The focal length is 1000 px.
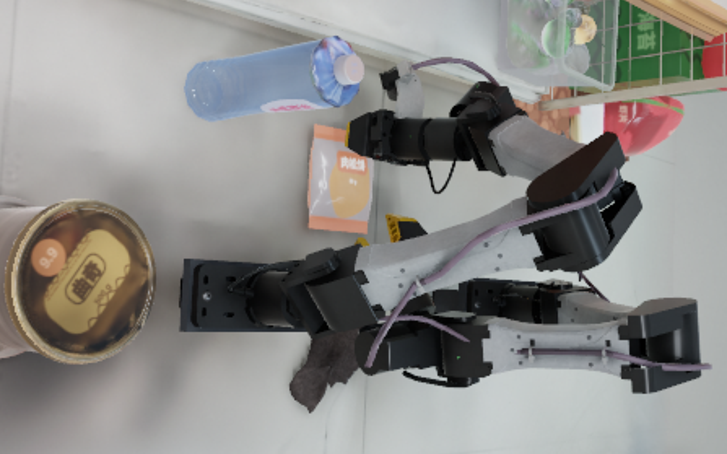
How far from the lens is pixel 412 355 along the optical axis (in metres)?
1.255

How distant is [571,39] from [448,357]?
54.7 cm

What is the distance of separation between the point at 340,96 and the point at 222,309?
0.272 m

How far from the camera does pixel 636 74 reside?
159.0cm

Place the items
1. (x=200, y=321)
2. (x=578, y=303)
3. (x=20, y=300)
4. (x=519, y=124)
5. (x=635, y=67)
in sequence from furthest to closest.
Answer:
(x=635, y=67) → (x=578, y=303) → (x=519, y=124) → (x=200, y=321) → (x=20, y=300)

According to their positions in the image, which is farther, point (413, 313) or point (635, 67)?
point (635, 67)

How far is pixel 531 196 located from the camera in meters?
1.007

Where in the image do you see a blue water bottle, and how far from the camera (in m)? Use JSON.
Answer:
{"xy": [222, 100], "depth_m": 1.211}

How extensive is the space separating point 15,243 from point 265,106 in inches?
14.27

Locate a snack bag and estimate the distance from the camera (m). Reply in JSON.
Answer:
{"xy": [329, 205], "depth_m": 1.396}

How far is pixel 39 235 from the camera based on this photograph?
36.36 inches

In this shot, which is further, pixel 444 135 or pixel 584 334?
pixel 444 135

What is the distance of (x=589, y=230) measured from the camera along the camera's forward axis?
1001 mm

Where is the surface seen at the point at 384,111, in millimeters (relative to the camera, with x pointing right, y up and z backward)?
(28, 153, -1326)

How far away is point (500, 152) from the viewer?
1195mm

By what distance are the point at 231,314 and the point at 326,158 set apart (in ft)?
1.095

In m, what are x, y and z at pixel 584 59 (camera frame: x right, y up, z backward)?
(0.342, 0.259, -1.545)

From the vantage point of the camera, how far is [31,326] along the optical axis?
91.6 centimetres

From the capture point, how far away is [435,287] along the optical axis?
1062mm
